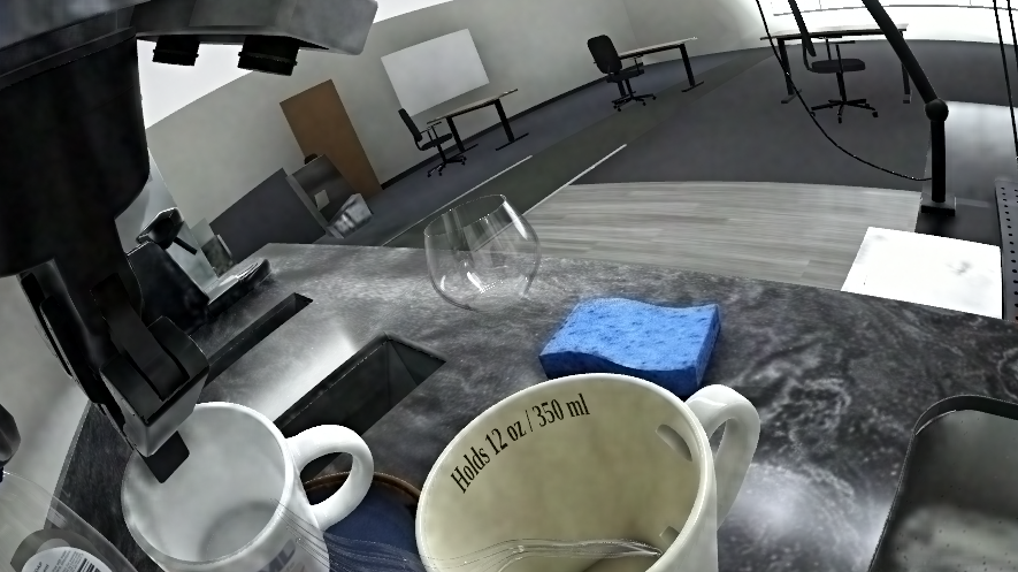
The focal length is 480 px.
- how far is the clear soap bottle at (76,563) from the black equipment at (154,269) in real life
Measure in millimetres.
- Approx. 980 millimetres.
- I'd like to know the width of the clear rounded container at (499,261). Measure in millimetres.
- Approx. 112 millimetres.
- Camera distance of the clear soap bottle? Measure in millimetres.
- Approx. 182 millimetres.
